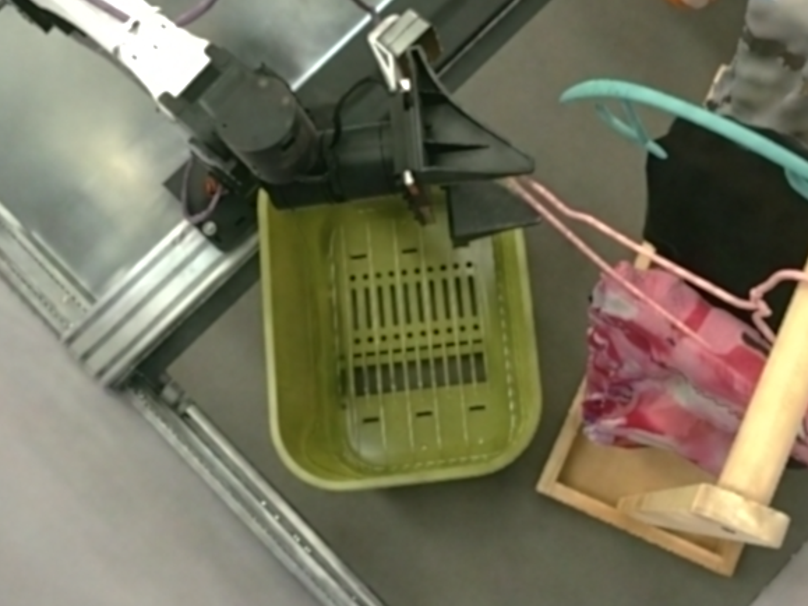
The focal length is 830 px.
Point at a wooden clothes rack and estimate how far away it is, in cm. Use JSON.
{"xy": [752, 472], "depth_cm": 42.9}
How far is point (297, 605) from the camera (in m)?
0.965
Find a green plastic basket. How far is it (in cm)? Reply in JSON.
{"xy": [317, 323], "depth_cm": 100.5}
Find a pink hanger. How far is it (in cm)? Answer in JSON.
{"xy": [766, 312], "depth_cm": 52.6}
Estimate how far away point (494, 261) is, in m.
1.045
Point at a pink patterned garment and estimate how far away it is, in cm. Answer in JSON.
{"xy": [617, 362], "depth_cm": 77.3}
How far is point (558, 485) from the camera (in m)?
0.948
